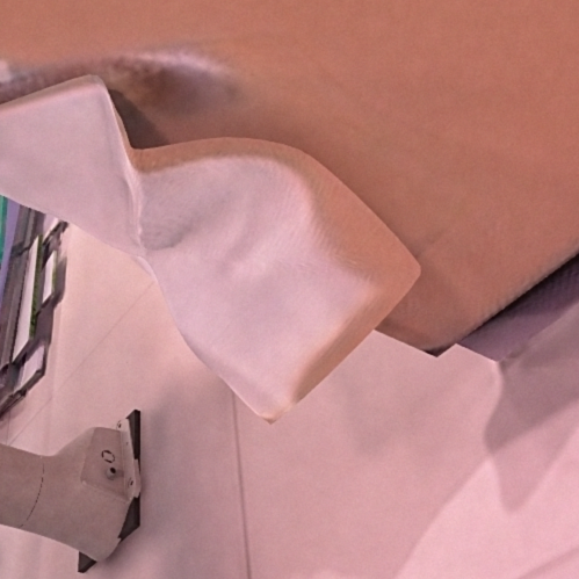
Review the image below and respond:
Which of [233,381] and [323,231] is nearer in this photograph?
[323,231]

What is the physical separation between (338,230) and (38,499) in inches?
32.98

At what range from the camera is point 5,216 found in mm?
2158

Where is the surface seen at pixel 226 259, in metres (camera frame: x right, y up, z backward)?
(-0.045, 0.022, -0.669)

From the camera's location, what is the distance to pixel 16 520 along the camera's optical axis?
1.31m

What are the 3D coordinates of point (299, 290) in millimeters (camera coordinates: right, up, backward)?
(7, -1, -682)

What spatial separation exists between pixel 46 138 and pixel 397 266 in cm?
25.7

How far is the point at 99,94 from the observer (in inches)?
23.52

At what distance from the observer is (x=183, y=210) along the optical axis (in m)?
0.64

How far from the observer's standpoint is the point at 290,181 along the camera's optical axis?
645 mm

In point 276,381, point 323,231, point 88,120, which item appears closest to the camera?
point 88,120

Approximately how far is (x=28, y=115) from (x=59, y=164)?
0.133ft

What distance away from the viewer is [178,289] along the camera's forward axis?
0.69m

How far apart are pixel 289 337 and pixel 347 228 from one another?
0.332ft

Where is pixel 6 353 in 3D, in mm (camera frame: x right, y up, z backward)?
(-610, -137, -1983)

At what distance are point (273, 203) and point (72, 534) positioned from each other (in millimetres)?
871

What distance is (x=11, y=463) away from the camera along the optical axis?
4.284ft

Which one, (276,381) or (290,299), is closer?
(290,299)

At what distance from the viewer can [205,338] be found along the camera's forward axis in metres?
0.71

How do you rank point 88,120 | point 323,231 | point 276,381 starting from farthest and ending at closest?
point 276,381 > point 323,231 > point 88,120

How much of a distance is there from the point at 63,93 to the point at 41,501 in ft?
2.85

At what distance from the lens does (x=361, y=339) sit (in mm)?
708

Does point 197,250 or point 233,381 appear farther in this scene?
point 233,381
